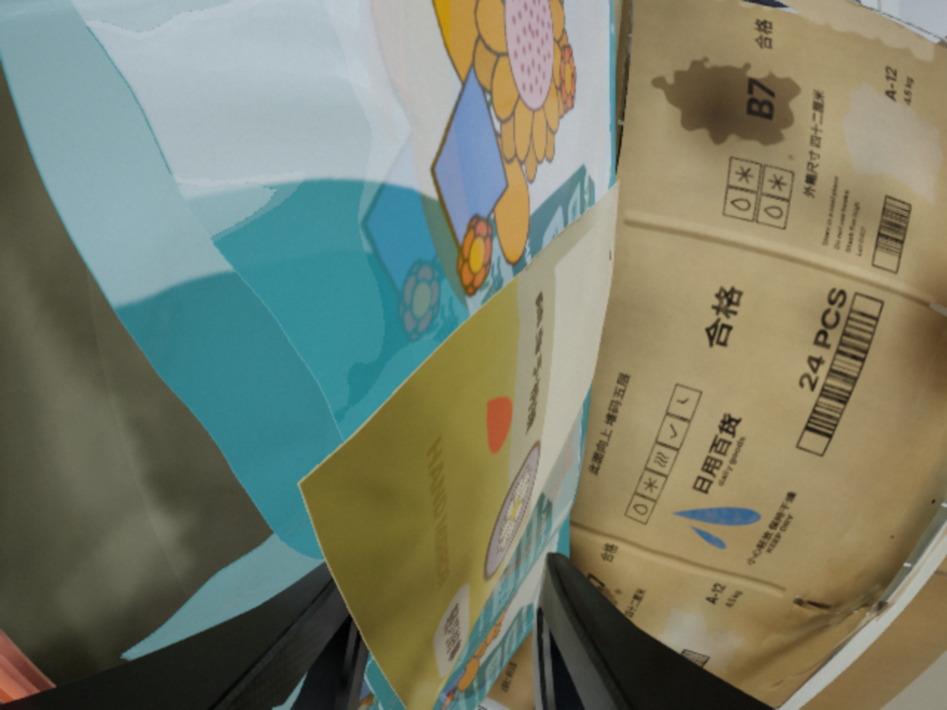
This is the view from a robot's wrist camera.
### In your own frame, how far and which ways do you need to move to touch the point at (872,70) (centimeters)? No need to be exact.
right by 22cm; up by 18cm; forward by 11cm

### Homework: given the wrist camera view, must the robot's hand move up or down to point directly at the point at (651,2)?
up

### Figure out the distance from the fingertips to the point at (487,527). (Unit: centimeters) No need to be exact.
2cm

